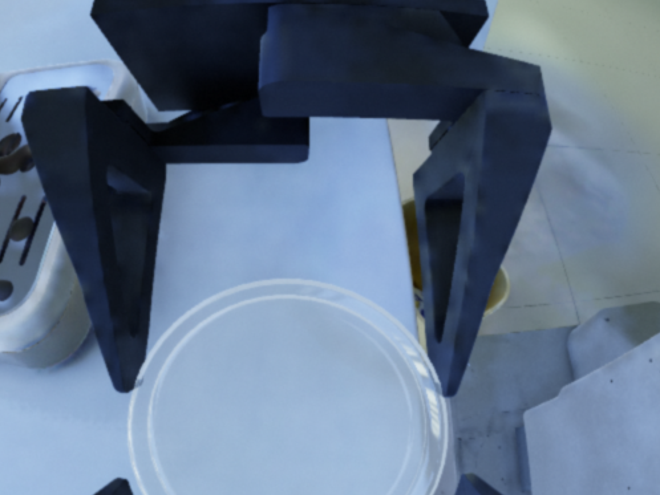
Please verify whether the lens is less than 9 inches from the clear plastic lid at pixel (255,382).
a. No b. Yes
b.

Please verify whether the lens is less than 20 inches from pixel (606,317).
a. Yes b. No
b.

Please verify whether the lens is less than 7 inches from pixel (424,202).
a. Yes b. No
a.

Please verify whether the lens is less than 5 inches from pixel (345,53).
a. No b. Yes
b.

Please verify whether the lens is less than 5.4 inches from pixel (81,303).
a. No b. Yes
a.

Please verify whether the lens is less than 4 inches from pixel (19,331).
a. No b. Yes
a.

